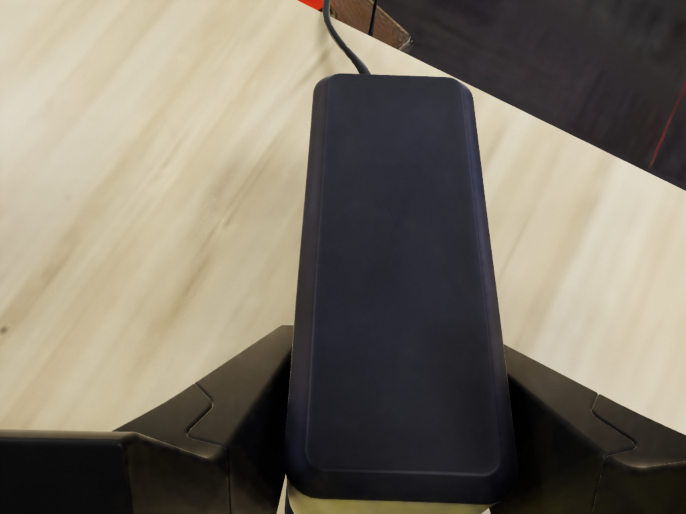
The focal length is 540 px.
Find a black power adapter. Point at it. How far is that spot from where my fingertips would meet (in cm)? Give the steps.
Where the fingertips would meet: pixel (367, 352), depth ≈ 11.2 cm
Black power adapter: pixel (406, 168), depth ≈ 8.8 cm
Forward = object depth - fingertip depth = 8.8 - 11.2 = -2.4 cm
Right of the fingertips ≈ 0.5 cm
Down from the fingertips ≈ -3.4 cm
Straight-line distance = sqrt(forward^2 + right^2 + down^2) = sqrt((-2.4)^2 + 0.5^2 + (-3.4)^2) = 4.2 cm
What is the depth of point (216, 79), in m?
0.179
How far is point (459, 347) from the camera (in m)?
0.073
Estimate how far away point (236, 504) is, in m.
0.063
